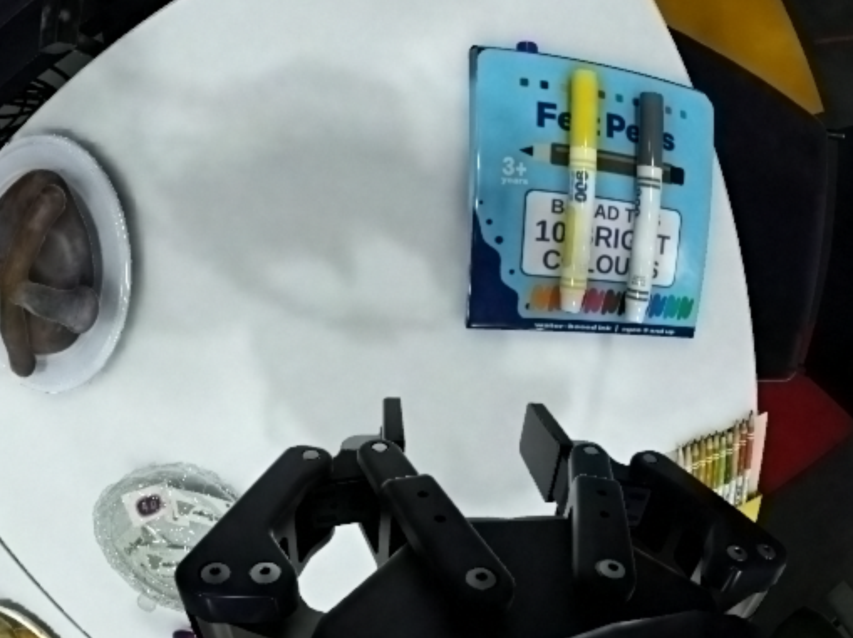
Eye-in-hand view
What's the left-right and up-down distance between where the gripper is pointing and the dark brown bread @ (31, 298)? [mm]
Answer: left: 247, then up: 48
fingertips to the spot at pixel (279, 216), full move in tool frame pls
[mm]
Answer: left: 93, then up: 78, then forward: 110
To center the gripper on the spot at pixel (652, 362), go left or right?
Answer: right
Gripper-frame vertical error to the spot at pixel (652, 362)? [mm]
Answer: down: 13
